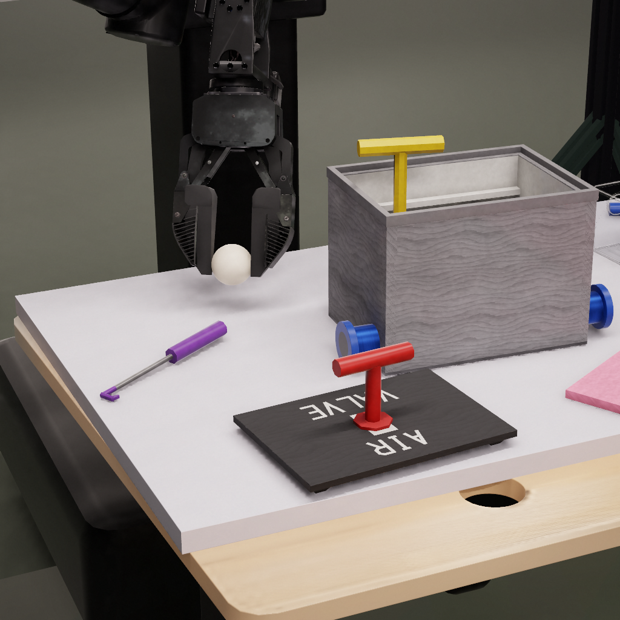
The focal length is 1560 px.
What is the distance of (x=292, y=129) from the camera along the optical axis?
1.927 meters

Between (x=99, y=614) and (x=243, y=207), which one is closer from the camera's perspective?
(x=99, y=614)

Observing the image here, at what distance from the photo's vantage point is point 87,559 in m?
1.767

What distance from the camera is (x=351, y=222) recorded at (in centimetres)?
140.2

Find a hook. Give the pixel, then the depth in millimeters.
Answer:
(183, 349), 1403 millimeters

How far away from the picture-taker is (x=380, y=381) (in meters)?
1.246

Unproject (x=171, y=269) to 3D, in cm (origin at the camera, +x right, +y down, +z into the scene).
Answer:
(-18.1, -5.2, 203.1)

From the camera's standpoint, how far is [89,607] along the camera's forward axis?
70.64 inches

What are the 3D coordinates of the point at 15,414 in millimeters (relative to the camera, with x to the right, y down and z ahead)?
(-388, 138, 2058)

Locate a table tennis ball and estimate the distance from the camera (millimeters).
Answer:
(235,261), 1481 millimeters

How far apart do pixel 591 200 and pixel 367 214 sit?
199mm

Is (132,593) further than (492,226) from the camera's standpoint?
Yes

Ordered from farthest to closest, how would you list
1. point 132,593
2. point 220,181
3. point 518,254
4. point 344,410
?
point 220,181 > point 132,593 > point 518,254 > point 344,410

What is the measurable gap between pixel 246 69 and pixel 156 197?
615 mm

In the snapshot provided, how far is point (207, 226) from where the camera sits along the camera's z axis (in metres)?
1.490

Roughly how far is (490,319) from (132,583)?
606mm

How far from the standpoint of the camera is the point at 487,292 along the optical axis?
1.377 metres

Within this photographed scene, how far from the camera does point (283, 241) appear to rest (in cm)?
148.1

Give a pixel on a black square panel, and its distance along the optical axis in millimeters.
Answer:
(304, 435), 1242 millimeters

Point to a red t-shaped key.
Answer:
[377, 418]

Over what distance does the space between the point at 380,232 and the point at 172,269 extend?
73.1 centimetres
